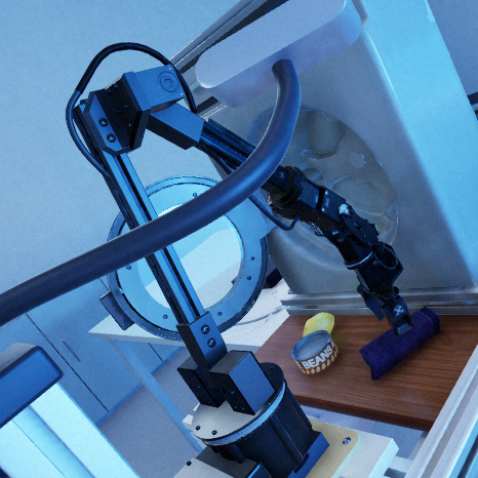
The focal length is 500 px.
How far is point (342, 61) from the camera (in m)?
0.571
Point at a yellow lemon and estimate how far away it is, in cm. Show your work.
Position in the image: (327, 319)
Edges: (304, 325), (334, 321)
Size in pixels = √((334 - 304)² + (325 - 321)²) = 30 px
Physical size ≈ 4.8 cm
Distance = focal length · physical size / size in pixels = 500 · 4.8 / 30 = 80.0 cm
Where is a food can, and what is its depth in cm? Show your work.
Position in the image: (310, 369)
Edges: (301, 370), (338, 348)
Size in pixels = √((338 - 301)² + (370 - 348)²) = 43 px
Physical size ≈ 6.3 cm
Distance = focal length · physical size / size in pixels = 500 · 6.3 / 43 = 73.3 cm
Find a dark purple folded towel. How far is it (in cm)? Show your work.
Position in the image: (397, 347)
Edges: (367, 365), (438, 317)
Size in pixels = √((438 - 367)² + (365 - 317)²) = 86 px
Physical size ≈ 11.3 cm
Distance = focal length · physical size / size in pixels = 500 · 11.3 / 86 = 65.7 cm
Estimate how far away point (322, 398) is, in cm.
67.7
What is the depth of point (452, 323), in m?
0.675
